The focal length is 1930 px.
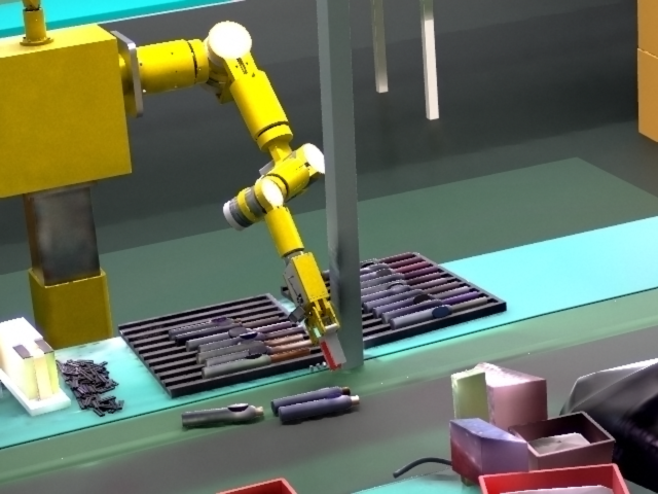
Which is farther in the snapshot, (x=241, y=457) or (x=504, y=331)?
(x=504, y=331)

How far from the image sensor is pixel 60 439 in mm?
3511

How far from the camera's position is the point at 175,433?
3.499 m

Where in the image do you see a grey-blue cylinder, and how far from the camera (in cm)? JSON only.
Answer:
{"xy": [406, 319], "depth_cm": 383.4}

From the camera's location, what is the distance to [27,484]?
3.351m

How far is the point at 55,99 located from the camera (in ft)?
12.942

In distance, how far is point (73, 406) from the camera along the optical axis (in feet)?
11.938

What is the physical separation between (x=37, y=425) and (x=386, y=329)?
729mm

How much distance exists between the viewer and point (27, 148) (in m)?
3.952

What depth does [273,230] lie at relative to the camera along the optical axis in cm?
365.8

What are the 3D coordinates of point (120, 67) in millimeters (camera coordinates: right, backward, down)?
(-435, -4026, -375)

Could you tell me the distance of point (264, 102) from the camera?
4009 millimetres

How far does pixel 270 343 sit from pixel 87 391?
0.373 m

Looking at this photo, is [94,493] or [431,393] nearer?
[94,493]

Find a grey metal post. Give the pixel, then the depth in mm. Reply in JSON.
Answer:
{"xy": [333, 24], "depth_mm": 3471}

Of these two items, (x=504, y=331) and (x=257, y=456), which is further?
(x=504, y=331)

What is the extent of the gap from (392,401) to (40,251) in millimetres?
922

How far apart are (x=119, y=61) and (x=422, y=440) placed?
114.0 centimetres

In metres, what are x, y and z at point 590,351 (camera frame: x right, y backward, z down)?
(0.505, -3.713, 0.201)

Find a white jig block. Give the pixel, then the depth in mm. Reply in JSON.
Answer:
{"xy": [32, 372], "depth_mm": 3628}
